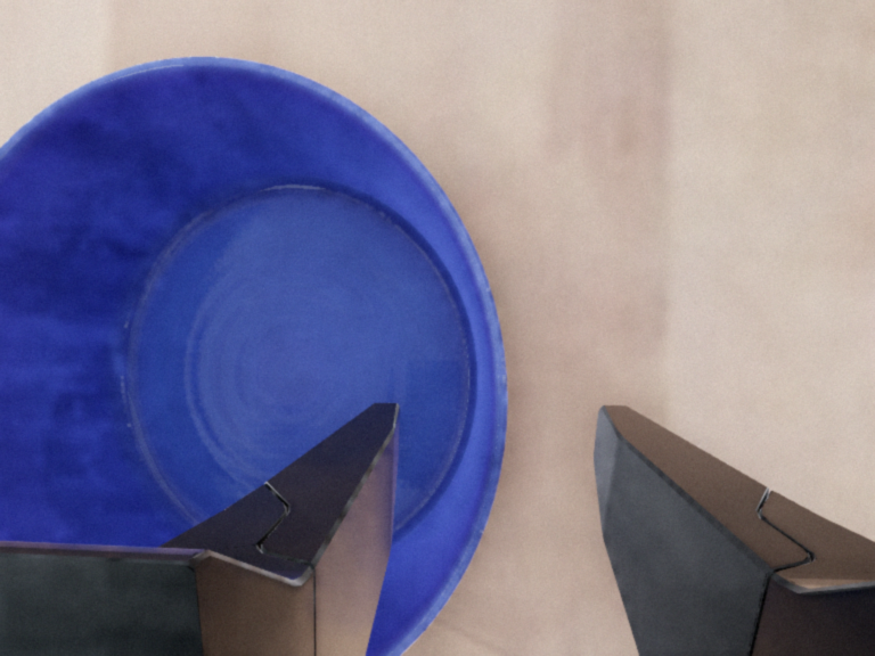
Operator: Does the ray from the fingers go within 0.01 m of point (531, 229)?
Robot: no
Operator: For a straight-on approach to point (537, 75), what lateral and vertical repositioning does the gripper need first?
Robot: 0.012 m right, 0.053 m up
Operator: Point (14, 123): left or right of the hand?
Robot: left
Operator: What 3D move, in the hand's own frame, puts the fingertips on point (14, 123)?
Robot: 0.125 m left, 0.040 m up, 0.098 m forward
